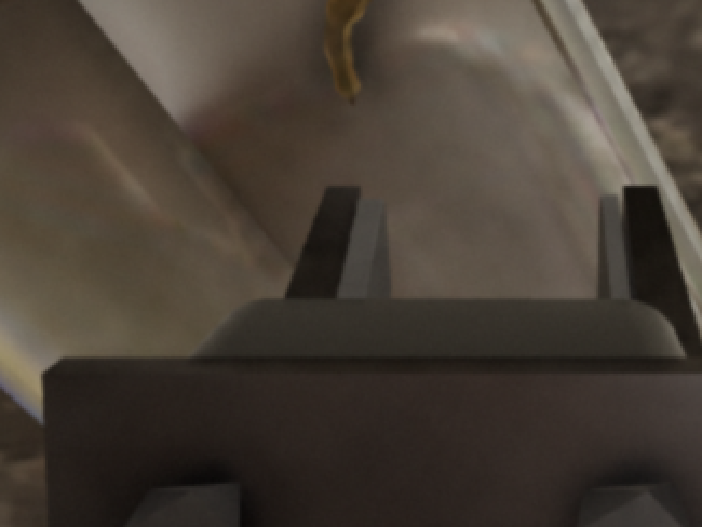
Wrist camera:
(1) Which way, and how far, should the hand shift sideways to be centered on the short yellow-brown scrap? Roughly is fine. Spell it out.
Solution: four centimetres left
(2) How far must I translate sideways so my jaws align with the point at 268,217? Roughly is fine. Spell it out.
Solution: six centimetres left
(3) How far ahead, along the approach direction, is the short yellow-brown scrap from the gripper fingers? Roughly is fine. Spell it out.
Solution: twelve centimetres
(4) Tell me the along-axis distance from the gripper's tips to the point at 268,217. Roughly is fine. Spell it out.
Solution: thirteen centimetres
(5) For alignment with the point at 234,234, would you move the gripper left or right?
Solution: left
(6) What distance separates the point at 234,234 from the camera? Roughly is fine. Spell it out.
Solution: twenty-nine centimetres
